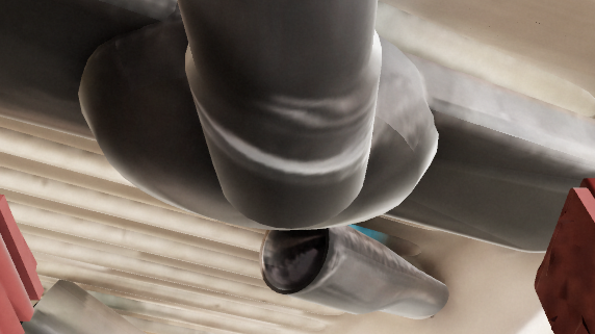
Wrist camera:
| the spot at pixel (338, 88) compared to the dark tube at pixel (325, 267), nearer | the spot at pixel (338, 88) |
| camera range to the spot at pixel (273, 33) | 81 millimetres |
| Distance (the spot at pixel (49, 306), the dark tube at pixel (325, 267)) | 161 millimetres |
